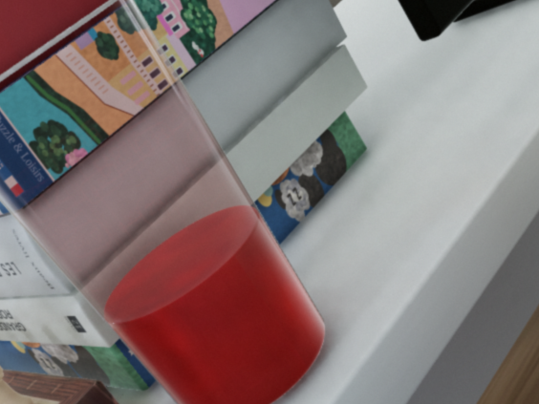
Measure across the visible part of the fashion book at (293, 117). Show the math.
Physical size ≈ 3.3 cm
Endpoints: (277, 101), (315, 139)
Size in pixels = √((315 − 277)² + (139 − 101)²) = 54 px
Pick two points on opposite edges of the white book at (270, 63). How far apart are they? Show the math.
Physical size ≈ 4.5 cm
Endpoints: (242, 30), (291, 87)
Size in pixels = √((291 − 242)² + (87 − 30)²) = 75 px
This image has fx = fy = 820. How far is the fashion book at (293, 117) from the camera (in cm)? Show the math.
Distance from the camera = focal length × physical size ÷ size in pixels = 820 × 3.3 ÷ 54 = 50.1 cm
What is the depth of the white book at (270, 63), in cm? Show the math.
Distance from the camera = focal length × physical size ÷ size in pixels = 820 × 4.5 ÷ 75 = 49.2 cm
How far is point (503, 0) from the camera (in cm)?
61.0
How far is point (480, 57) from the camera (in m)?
0.547
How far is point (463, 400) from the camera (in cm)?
39.8
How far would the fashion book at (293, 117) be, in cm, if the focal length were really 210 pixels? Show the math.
Distance from the camera = focal length × physical size ÷ size in pixels = 210 × 3.3 ÷ 54 = 12.8 cm
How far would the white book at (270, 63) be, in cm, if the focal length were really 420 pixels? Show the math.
Distance from the camera = focal length × physical size ÷ size in pixels = 420 × 4.5 ÷ 75 = 25.2 cm
